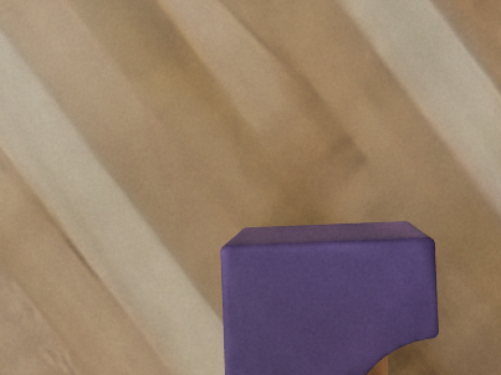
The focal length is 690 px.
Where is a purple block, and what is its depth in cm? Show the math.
Location: (274, 277)
Opposite edges: (224, 346), (425, 339)
Apparent span = sqrt((425 - 224)^2 + (346 - 339)^2) = 201 px
True span: about 3.7 cm
Depth = focal length * true span / apparent span = 690 * 3.7 / 201 = 12.7 cm
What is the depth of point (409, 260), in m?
0.13
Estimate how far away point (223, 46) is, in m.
0.25
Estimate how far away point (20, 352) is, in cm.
25.8
